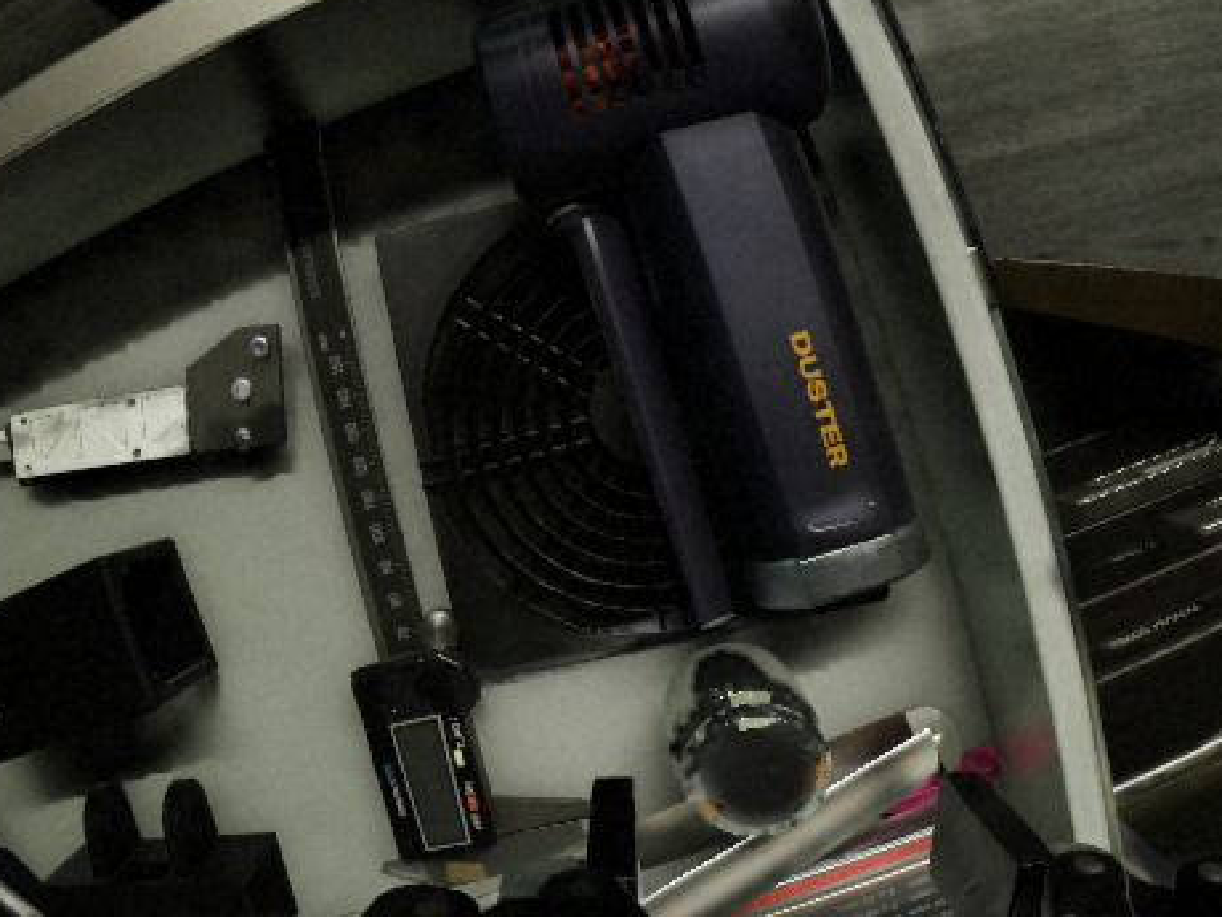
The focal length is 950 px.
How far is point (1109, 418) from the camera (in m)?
1.03
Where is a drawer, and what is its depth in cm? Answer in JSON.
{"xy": [1114, 620], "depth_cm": 42.7}
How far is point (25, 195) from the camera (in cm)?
20.9
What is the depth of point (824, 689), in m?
0.27
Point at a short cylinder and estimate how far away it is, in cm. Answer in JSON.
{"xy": [782, 772], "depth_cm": 21.2}
